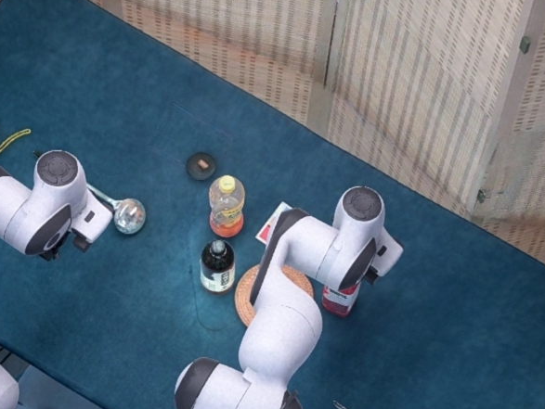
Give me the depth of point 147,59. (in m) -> Somewhere near 4.33 metres.
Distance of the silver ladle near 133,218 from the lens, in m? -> Close to 4.17 metres.
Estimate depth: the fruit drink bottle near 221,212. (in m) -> About 4.07 metres from the camera.
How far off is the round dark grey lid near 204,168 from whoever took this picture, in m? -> Roughly 4.22 metres from the viewpoint.
